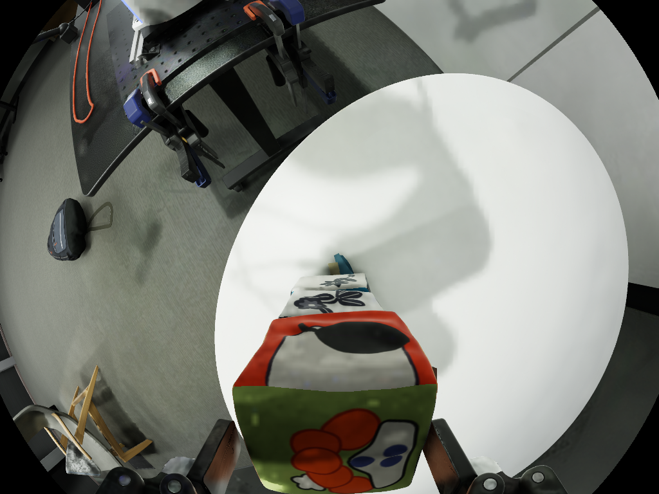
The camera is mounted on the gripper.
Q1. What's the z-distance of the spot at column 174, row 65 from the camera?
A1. I'd say 0.238 m.

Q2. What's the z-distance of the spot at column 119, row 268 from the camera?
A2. I'd say 1.068 m.

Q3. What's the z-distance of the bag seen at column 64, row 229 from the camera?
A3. I'd say 0.879 m.

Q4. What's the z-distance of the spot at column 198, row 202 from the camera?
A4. I'd say 1.042 m.

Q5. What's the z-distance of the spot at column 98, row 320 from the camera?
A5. I'd say 1.091 m.

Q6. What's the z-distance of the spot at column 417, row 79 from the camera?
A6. I'd say 0.294 m.

